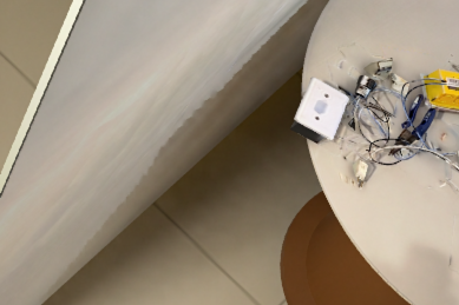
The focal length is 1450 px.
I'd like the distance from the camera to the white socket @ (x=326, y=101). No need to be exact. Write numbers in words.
Two hundred ninety-six centimetres
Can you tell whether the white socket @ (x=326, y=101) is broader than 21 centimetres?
No
